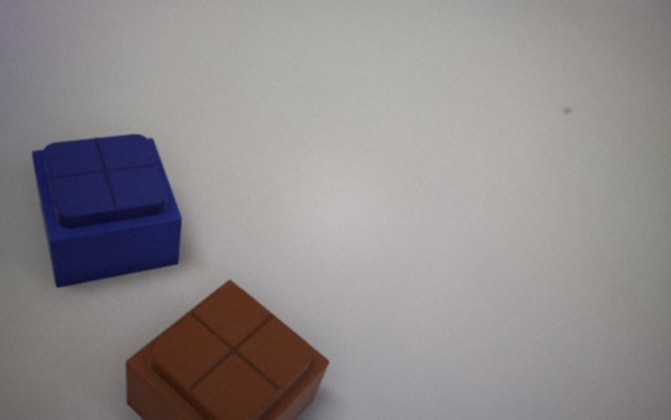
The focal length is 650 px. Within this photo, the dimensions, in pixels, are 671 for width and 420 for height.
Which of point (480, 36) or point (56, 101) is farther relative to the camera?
point (480, 36)

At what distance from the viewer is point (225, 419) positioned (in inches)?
5.03

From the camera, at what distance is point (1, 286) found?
0.16 m

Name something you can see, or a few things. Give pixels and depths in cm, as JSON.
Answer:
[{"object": "blue square brick", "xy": [106, 197], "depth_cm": 15.9}]

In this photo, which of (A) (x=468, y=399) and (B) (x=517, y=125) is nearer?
(A) (x=468, y=399)

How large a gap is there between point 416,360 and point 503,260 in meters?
0.05

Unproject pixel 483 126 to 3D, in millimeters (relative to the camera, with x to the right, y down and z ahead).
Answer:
(59, -33, 257)

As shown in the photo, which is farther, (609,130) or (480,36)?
(480,36)

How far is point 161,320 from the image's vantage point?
167 millimetres

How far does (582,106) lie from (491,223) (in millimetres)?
99

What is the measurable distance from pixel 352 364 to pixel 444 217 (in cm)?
6.8

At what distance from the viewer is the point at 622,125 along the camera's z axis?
28.1 centimetres

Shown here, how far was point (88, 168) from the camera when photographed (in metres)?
0.16

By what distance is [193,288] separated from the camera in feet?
0.58

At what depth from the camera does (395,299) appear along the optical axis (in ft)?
0.62

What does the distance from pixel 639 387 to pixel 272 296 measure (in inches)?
4.28

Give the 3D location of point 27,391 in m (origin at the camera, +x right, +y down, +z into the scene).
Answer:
(-0.070, 0.041, 0.147)

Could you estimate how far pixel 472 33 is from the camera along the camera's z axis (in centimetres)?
30.7
